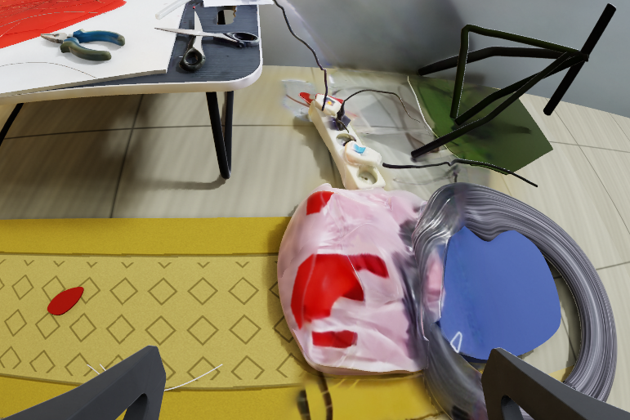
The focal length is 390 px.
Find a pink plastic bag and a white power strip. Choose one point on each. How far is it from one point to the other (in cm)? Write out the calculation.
Pink plastic bag: at (360, 262), depth ≈ 52.3 cm
White power strip: at (358, 159), depth ≈ 68.1 cm
Offset across the image ≈ 16.3 cm
Depth offset = 68.1 − 52.3 = 15.8 cm
Total distance = √(offset across the image² + depth offset²) = √(16.3² + 15.8²) = 22.7 cm
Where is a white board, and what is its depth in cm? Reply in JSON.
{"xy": [157, 49], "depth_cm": 45.3}
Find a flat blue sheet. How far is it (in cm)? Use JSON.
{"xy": [474, 319], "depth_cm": 55.3}
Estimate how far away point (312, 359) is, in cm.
49.0
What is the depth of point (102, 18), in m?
0.493
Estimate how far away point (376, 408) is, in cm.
47.8
